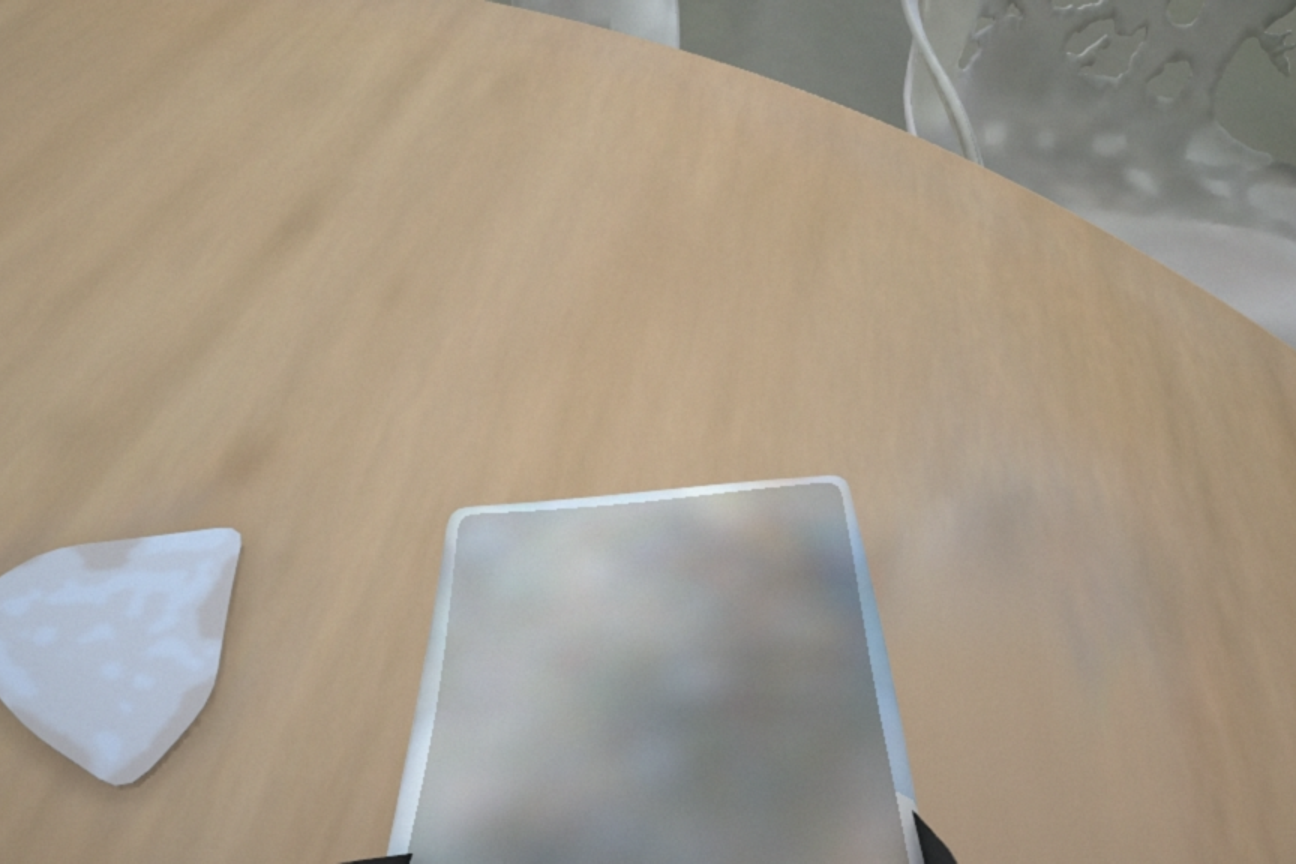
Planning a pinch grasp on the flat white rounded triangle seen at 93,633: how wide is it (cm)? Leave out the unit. 6.2
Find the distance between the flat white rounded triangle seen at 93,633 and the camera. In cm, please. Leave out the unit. 25.1
